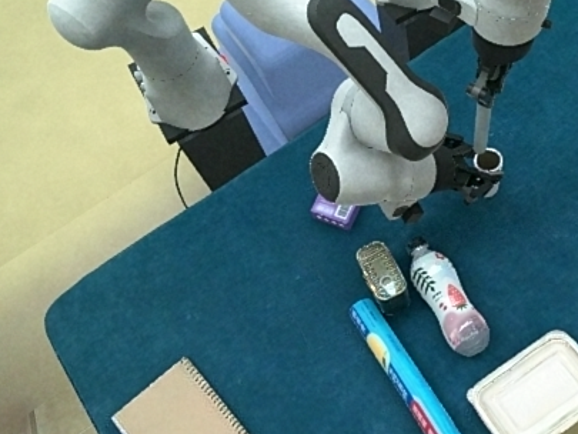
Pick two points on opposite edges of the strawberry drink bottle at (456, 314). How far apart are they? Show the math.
True size ≈ 19.9 cm
Edge pixels: (417, 248), (479, 352)
Size in the image = sqrt((479 - 417)^2 + (352 - 248)^2) = 121 px
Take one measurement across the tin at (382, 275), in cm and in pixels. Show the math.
True size ≈ 12.6 cm
Edge pixels: (367, 245), (400, 311)
Size in the image = sqrt((400 - 367)^2 + (311 - 245)^2) = 74 px
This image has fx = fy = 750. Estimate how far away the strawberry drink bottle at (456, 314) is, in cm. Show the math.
Depth = focal length * true size / size in the image = 750 * 19.9 / 121 = 123.3 cm
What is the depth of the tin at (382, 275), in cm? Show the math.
Depth = focal length * true size / size in the image = 750 * 12.6 / 74 = 127.7 cm
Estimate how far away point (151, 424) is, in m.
1.236
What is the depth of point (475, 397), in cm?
116.2
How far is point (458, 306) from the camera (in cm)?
119.7
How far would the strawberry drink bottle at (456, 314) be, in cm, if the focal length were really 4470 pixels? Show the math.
Depth = focal length * true size / size in the image = 4470 * 19.9 / 121 = 735.1 cm
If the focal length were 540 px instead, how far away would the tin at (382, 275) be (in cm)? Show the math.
Depth = focal length * true size / size in the image = 540 * 12.6 / 74 = 91.9 cm
